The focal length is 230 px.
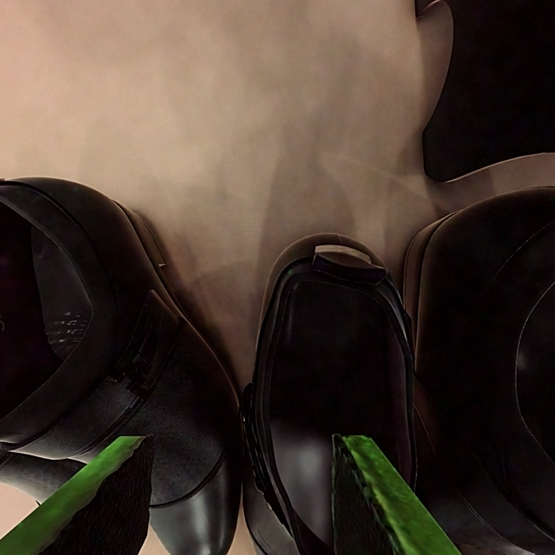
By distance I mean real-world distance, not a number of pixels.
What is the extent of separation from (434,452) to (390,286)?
0.096m

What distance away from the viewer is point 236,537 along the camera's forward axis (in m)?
0.184

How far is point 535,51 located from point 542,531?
17.5cm

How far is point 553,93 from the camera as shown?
0.091 m

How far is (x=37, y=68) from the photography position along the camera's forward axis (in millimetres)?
191

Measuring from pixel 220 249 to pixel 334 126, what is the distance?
0.411ft

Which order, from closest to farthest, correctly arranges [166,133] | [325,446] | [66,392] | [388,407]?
[66,392] < [388,407] < [325,446] < [166,133]

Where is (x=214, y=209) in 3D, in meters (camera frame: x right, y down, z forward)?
(-0.051, -0.054, 0.182)

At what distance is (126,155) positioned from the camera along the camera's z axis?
0.186 meters

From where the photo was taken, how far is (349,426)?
144 millimetres

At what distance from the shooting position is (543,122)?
95 millimetres

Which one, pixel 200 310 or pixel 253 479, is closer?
pixel 253 479

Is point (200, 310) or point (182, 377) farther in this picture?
point (200, 310)

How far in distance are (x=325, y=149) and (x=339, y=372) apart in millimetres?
158

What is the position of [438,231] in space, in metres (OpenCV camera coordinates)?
(0.089, -0.025, 0.133)

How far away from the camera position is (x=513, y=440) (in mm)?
87

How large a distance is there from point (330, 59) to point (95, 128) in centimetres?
19.5

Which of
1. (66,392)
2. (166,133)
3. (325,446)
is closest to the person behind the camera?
(66,392)

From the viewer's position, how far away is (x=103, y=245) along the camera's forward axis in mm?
119

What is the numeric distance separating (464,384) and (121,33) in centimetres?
33.1

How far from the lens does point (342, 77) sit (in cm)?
17.4

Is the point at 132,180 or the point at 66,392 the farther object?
the point at 132,180

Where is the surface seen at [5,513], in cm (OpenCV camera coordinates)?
(-25.9, 22.3, 19.9)
